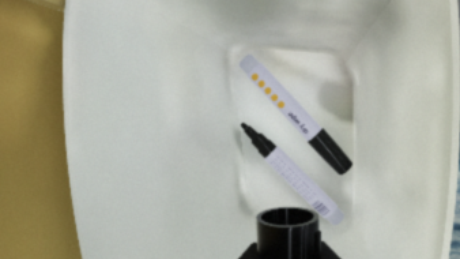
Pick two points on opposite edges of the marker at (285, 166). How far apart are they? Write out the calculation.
Real size ≈ 12.1 cm
Opposite edges: (241, 122), (340, 222)
Size in pixels = √((340 - 241)² + (222 - 122)²) = 141 px
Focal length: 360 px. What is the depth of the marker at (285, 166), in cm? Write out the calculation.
Depth = focal length × real size / size in pixels = 360 × 12.1 / 141 = 30.9 cm
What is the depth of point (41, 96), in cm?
11.2
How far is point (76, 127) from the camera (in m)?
0.126
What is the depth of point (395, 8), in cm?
16.3
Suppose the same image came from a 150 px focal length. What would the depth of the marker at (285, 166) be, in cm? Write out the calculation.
Depth = focal length × real size / size in pixels = 150 × 12.1 / 141 = 12.9 cm
